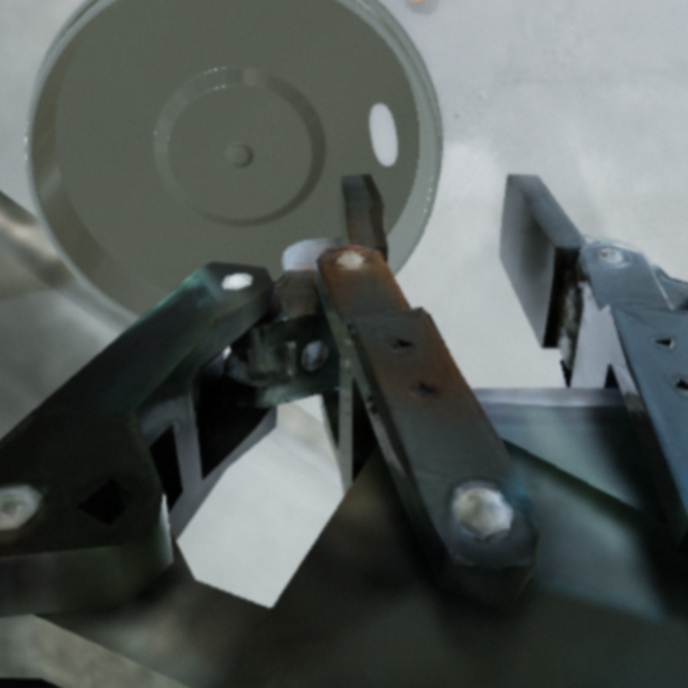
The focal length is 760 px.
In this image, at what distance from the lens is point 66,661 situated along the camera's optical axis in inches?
3.41

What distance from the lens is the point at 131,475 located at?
8.8 cm

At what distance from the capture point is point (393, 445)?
87 mm

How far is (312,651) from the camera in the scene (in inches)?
3.03

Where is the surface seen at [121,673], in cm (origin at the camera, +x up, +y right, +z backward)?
(-2.9, -2.1, -8.3)

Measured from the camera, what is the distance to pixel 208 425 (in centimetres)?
12.8

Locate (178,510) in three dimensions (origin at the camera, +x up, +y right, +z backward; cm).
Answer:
(-2.0, -2.3, -11.3)

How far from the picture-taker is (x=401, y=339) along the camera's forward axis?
0.332ft

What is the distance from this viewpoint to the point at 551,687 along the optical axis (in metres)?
0.07

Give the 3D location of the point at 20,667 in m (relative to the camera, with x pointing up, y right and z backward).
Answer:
(-0.031, -0.033, -0.089)

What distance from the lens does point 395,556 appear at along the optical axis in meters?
0.08

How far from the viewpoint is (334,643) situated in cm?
7.7

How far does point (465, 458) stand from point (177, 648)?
3.3 centimetres
